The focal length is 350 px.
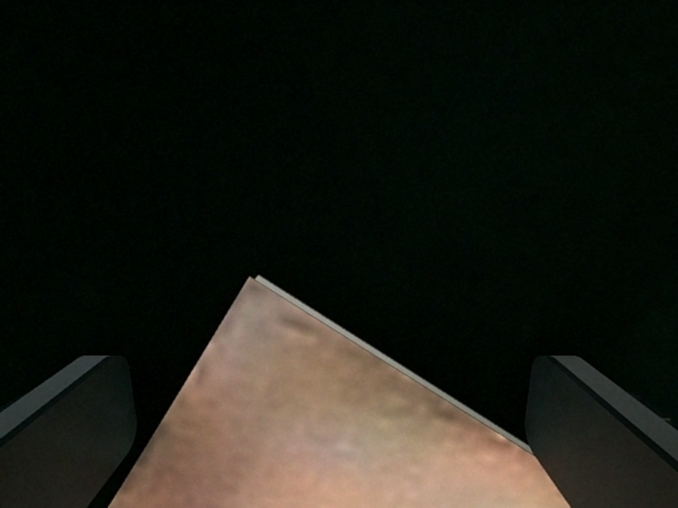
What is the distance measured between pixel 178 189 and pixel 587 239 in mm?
84

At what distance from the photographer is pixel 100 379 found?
0.065 meters

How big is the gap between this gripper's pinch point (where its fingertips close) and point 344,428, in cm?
1.1

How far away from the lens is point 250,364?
0.069 metres

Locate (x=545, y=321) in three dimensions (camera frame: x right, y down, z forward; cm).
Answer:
(4.4, 1.4, 7.6)

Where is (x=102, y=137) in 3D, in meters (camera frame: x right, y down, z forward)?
(-0.046, -0.023, 0.068)

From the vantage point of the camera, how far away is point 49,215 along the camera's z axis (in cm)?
7.2

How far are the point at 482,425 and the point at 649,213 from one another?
0.179 ft

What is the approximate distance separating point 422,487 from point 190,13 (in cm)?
10.4

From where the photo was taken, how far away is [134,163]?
6.9cm

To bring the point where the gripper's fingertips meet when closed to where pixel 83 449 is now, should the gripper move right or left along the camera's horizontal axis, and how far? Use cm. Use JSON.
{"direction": "left", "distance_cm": 4.2}

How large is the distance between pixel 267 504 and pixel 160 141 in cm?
7.9

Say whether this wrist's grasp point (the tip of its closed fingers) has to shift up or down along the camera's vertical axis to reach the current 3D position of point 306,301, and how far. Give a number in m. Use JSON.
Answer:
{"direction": "up", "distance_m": 0.019}

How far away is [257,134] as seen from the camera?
6.8 cm

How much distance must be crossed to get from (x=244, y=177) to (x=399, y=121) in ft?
0.106

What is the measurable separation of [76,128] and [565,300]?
105mm

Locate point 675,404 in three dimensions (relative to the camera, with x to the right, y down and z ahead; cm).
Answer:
(7.6, 3.4, 8.0)

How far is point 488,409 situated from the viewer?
8.1 centimetres

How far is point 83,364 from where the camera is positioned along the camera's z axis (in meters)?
0.066

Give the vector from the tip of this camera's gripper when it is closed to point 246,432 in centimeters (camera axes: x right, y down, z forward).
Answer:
(-1.7, 0.8, -0.8)

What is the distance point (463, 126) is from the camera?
0.222 feet

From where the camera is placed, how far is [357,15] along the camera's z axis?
64mm
